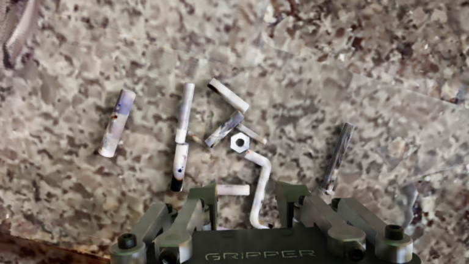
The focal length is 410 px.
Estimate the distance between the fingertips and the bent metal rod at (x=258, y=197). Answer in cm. 4.3 cm.
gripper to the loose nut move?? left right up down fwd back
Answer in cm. Right by 0.2 cm, up by 1.9 cm, forward by 3.8 cm.
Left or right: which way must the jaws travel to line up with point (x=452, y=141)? Right.
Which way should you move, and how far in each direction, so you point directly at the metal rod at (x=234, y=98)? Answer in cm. Left by 0.6 cm, up by 4.6 cm.
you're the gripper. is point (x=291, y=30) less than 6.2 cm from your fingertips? No.
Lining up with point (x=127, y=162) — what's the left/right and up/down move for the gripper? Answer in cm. Left by 7.7 cm, up by 0.3 cm.
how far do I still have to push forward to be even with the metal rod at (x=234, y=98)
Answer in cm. 3.6 cm.
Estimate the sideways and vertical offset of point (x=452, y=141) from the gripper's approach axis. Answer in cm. Right by 14.3 cm, up by 1.6 cm.
